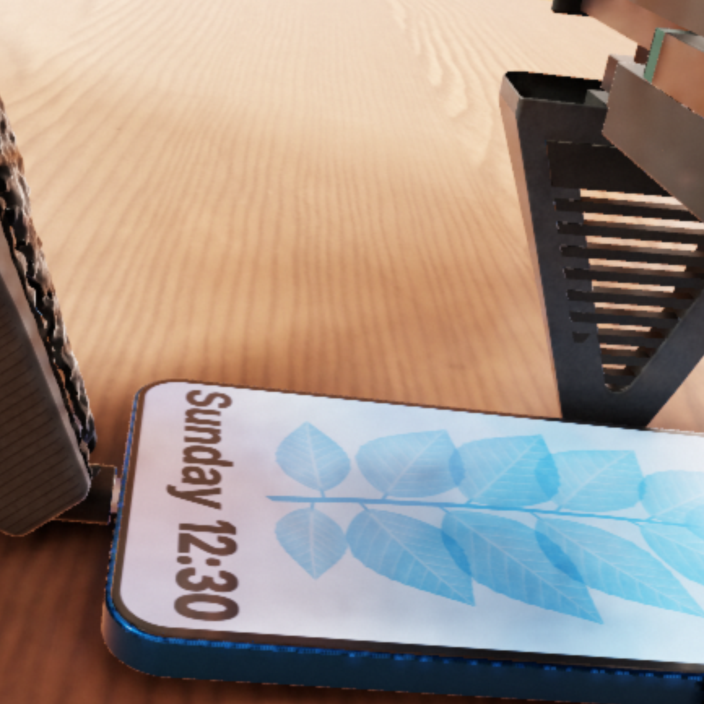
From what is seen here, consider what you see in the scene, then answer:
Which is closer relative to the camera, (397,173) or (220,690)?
(220,690)

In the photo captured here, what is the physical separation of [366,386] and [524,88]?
71 millimetres

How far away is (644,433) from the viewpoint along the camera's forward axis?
0.710ft

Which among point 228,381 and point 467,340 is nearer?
point 228,381

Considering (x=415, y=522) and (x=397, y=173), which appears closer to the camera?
(x=415, y=522)

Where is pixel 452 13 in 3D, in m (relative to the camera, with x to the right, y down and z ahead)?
(0.075, -0.251, 0.770)

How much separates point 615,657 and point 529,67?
1.740 ft

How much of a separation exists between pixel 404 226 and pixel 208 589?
202mm

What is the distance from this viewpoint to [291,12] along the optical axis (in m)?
0.650

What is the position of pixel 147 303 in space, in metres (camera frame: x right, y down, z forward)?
(-0.050, -0.012, 0.246)

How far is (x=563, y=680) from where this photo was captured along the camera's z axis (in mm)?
146

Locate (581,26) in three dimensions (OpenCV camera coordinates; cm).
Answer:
(18.4, -26.1, 83.5)

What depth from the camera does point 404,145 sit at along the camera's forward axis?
0.417 m

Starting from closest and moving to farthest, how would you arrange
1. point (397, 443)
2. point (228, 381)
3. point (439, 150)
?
point (397, 443), point (228, 381), point (439, 150)

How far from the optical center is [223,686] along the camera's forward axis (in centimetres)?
14.2

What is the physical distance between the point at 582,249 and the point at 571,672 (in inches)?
3.45

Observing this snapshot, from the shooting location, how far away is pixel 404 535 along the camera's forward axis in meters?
0.167

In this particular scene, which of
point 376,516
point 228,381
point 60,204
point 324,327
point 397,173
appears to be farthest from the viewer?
point 397,173

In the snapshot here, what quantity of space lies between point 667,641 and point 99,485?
0.302 feet

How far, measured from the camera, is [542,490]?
0.188 metres

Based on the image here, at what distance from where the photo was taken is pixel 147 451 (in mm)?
175

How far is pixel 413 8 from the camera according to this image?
0.757 metres

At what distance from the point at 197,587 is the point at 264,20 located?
1.695 ft
